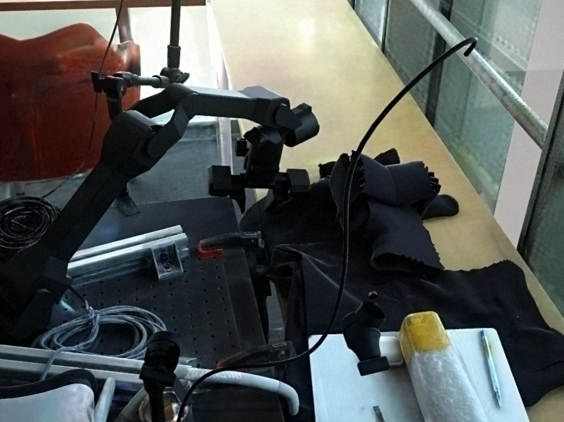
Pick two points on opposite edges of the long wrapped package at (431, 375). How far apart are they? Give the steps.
Actual size: about 7.5 cm
Edges: (412, 384), (460, 362)
Size in the image = sqrt((460 - 412)^2 + (384 - 362)^2) = 53 px
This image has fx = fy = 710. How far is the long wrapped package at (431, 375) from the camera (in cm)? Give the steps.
Distance from the camera = focal length * actual size / size in the image = 710 * 7.5 / 53 = 100.5 cm
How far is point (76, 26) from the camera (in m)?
1.886
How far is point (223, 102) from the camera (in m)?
1.093
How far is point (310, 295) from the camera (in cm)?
113.7
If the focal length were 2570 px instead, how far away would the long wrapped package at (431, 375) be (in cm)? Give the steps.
Distance from the camera = focal length * actual size / size in the image = 2570 * 7.5 / 53 = 363.7 cm
